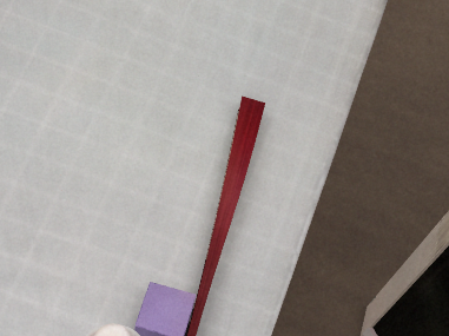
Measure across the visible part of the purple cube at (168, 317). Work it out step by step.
Real size ≈ 5.2 cm
Edge pixels: (140, 309), (188, 323)
Size in pixels = √((188 − 140)² + (323 − 309)²) = 50 px
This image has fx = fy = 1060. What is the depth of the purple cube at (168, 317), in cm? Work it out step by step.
Distance from the camera = focal length × real size / size in pixels = 1060 × 5.2 / 50 = 110.2 cm
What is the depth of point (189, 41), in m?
1.29
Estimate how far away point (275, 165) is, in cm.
125.3
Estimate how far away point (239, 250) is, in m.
1.20
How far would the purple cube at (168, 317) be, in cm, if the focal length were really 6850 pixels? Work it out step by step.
Distance from the camera = focal length × real size / size in pixels = 6850 × 5.2 / 50 = 712.4 cm
